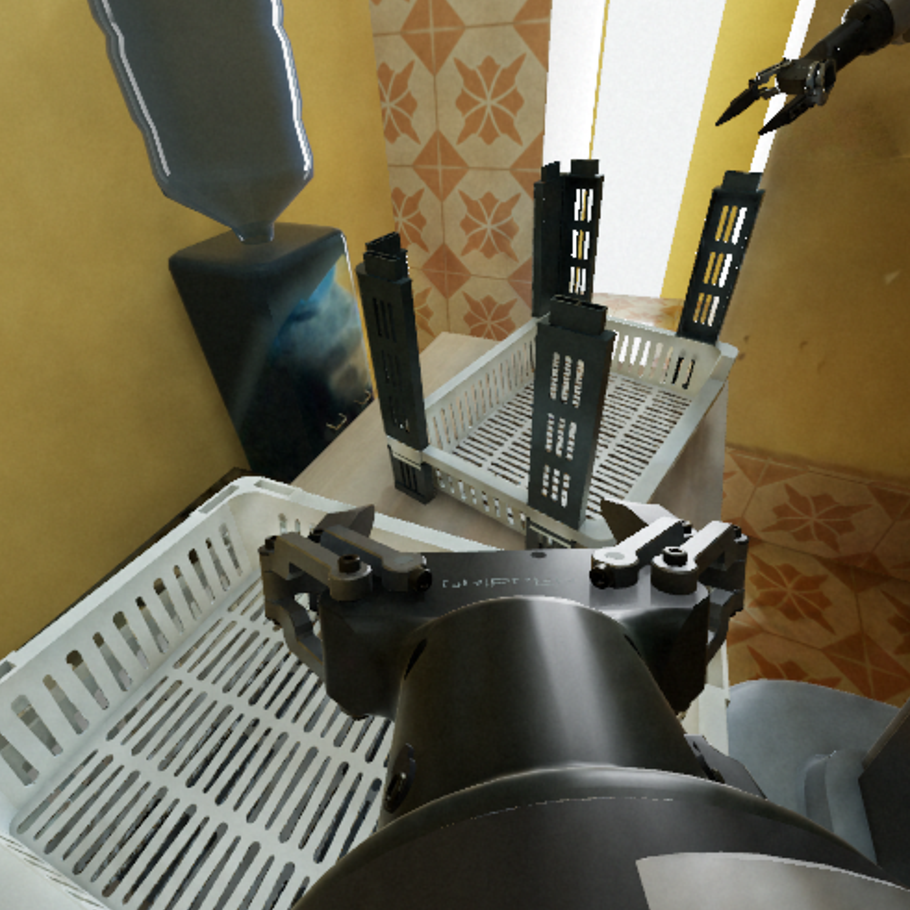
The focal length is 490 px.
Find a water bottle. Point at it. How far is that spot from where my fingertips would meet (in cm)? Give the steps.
Where the fingertips would meet: pixel (486, 499), depth ≈ 23.4 cm
Water bottle: pixel (152, 17), depth ≈ 64.2 cm
Forward = object depth - fingertip depth = 64.2 - 23.4 = 40.8 cm
Right of the fingertips ≈ -40.2 cm
Down from the fingertips ≈ -57.7 cm
Total distance = √(forward² + right² + down²) = √(40.8² + (-40.2)² + (-57.7)²) = 81.3 cm
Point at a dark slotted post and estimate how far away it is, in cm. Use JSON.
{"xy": [590, 343], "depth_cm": 33.8}
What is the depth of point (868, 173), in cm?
89.1
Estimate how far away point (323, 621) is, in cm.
11.4
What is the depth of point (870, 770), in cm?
66.0
